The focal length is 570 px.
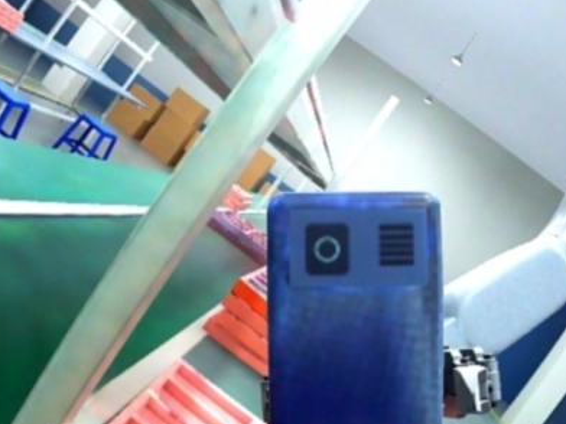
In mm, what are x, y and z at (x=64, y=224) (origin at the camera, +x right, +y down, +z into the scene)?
(-472, 33, 1174)

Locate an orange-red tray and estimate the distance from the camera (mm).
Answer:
(238, 326), 1143 mm

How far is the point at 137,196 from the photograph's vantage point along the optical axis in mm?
1900

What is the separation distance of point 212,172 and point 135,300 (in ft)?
0.372

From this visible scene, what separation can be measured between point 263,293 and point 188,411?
1.494ft

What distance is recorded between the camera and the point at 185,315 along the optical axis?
3.943 feet

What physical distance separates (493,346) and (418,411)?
1.172 feet

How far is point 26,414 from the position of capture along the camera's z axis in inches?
16.79

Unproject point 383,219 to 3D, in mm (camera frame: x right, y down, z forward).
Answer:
(30, 3, 171)

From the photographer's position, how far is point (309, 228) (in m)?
0.174

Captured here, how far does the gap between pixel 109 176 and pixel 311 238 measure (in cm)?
179.4

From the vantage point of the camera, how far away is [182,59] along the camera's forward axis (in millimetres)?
1142

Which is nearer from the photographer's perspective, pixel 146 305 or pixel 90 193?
pixel 146 305

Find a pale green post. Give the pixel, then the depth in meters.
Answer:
(202, 162), 0.413 meters

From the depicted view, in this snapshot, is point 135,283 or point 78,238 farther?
point 78,238

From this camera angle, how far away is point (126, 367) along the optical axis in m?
0.816

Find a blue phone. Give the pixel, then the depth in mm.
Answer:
(390, 418), 167 mm

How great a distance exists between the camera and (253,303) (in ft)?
3.754

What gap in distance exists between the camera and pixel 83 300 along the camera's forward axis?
91.6 cm
